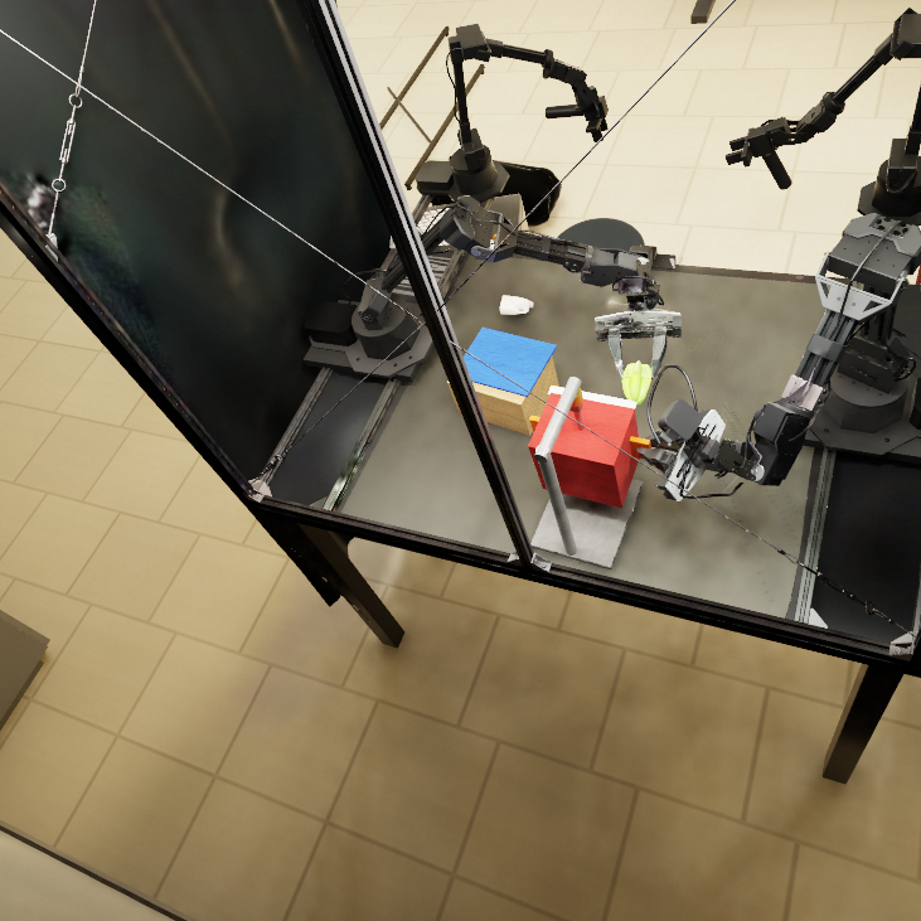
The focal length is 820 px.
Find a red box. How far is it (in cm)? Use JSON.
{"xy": [561, 449], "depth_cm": 130.8}
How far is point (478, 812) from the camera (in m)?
1.943
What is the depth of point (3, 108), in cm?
105.6
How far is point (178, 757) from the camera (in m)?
2.203
